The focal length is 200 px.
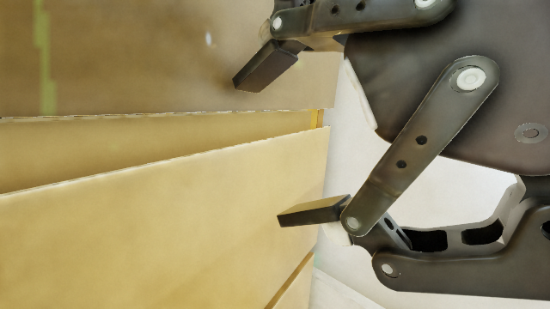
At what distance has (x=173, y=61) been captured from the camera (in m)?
0.097

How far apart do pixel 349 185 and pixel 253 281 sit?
0.752 ft

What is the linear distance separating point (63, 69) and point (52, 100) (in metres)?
0.011

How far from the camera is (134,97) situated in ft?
0.286

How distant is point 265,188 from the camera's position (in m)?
0.181

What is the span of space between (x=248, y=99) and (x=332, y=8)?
8.4 cm

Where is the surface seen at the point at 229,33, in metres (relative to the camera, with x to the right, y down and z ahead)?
(-0.027, -0.073, 0.119)

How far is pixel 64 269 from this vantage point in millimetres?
79

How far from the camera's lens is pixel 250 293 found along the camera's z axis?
7.76 inches

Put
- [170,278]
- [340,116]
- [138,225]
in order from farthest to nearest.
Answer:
1. [340,116]
2. [170,278]
3. [138,225]

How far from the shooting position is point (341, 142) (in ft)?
1.130

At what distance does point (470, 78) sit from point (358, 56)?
3.4cm

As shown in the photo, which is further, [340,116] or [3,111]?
[340,116]

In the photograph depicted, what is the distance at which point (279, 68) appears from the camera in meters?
0.113

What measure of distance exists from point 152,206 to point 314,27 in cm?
11.3

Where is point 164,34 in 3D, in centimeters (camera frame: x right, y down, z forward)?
(-5.2, -5.6, 9.1)

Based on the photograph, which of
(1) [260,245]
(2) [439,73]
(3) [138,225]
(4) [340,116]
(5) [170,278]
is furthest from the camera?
(4) [340,116]

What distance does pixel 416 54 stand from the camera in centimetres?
6.1

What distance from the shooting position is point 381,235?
7.6 cm

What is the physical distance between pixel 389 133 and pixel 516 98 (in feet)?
0.095

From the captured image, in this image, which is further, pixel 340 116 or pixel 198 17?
pixel 340 116

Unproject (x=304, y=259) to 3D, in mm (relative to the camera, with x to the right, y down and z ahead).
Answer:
(50, 178, 330)

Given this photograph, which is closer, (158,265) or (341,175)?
(158,265)
